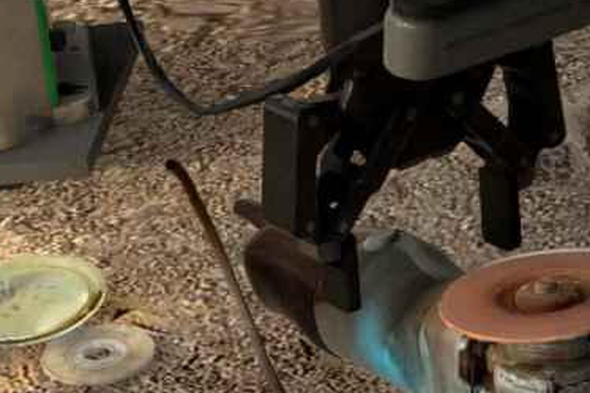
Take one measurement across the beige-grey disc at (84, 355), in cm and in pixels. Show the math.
Actual span ≈ 5.9 cm
Endpoints: (41, 361), (154, 348)
Span in pixels = √((154 - 41)² + (361 - 348)²) = 114 px
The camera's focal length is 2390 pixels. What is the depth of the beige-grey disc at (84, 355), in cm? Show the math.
Depth = focal length × actual span / span in pixels = 2390 × 5.9 / 114 = 123.7 cm
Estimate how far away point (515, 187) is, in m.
1.10
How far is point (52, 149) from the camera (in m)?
1.38
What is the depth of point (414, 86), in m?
1.05
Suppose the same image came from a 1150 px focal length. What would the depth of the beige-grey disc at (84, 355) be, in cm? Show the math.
Depth = focal length × actual span / span in pixels = 1150 × 5.9 / 114 = 59.5 cm
